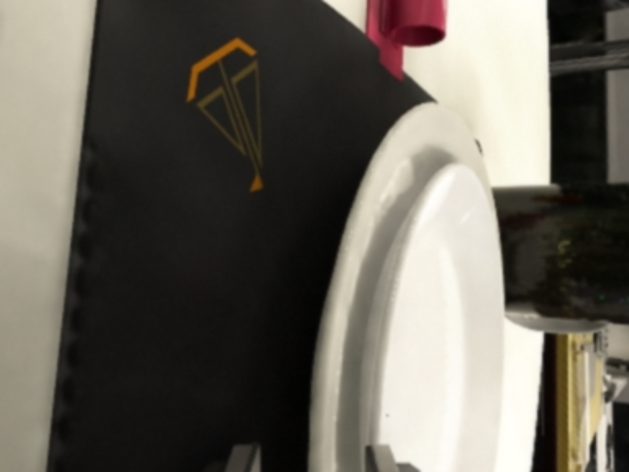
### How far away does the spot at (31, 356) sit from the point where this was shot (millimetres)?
roughly 117 mm

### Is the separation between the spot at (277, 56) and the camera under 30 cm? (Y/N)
Y

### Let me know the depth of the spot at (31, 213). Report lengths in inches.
roughly 4.6 in

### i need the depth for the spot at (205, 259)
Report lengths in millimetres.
roughly 159 mm

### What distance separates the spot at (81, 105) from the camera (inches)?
roughly 4.9 in

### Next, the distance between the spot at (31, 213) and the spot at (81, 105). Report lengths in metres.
roughly 0.025 m

